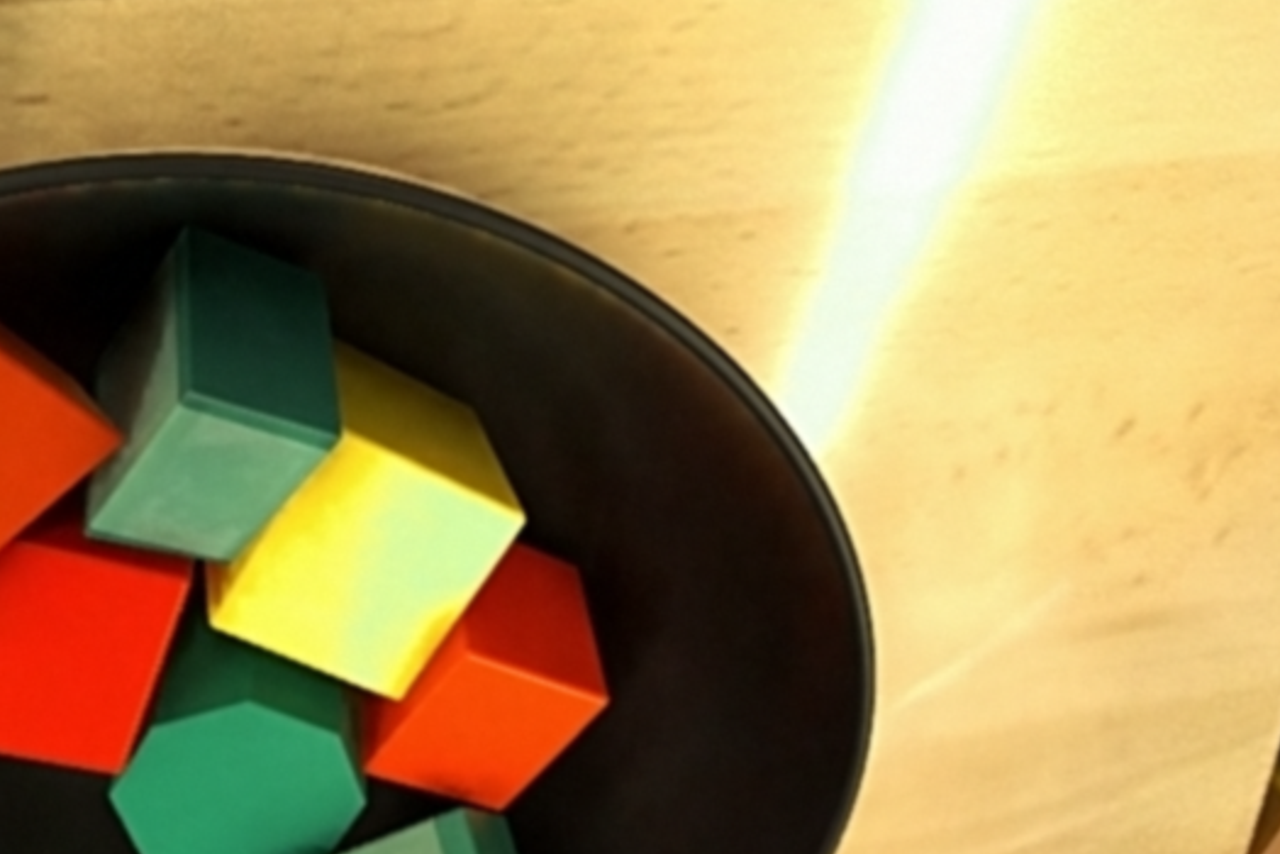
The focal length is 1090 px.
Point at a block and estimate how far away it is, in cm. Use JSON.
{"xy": [223, 350], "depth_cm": 14.2}
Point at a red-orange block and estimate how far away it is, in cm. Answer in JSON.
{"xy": [488, 716], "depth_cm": 17.3}
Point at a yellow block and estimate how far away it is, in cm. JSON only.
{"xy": [386, 496], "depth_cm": 15.8}
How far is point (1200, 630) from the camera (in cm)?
24.3
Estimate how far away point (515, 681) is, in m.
0.17
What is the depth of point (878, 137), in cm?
18.3
